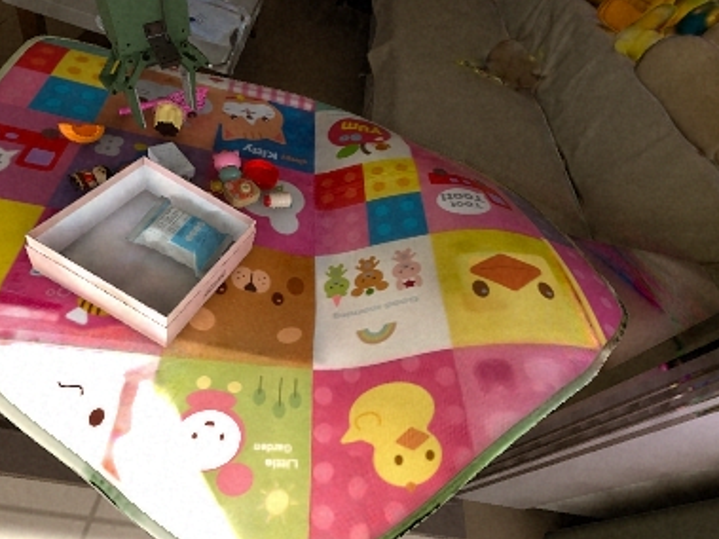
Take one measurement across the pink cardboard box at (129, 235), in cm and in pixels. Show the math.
Physical size ≈ 21.2 cm
Edge pixels: (74, 202), (217, 288)
Apparent size = √((217 - 74)² + (288 - 202)²) = 167 px
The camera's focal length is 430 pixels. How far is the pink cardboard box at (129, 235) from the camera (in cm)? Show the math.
Distance = focal length · physical size / apparent size = 430 · 21.2 / 167 = 54.6 cm
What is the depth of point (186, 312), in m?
0.539
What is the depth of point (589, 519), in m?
1.114
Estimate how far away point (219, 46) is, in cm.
123.7
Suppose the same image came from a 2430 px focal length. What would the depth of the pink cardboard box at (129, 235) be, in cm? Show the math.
Distance = focal length · physical size / apparent size = 2430 · 21.2 / 167 = 308.5 cm
